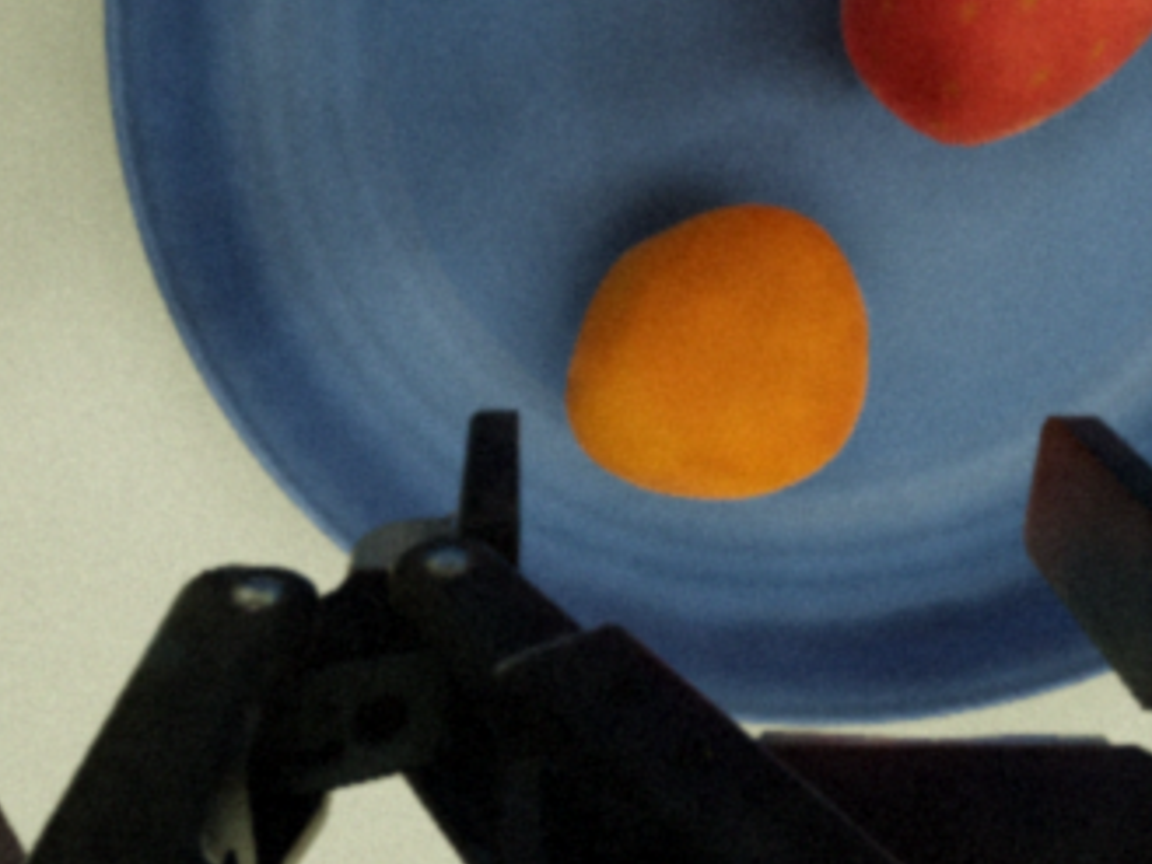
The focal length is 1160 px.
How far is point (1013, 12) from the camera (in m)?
0.163
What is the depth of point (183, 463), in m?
0.262
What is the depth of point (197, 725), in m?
0.094
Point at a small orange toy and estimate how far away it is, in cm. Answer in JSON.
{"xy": [768, 313], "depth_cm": 19.1}
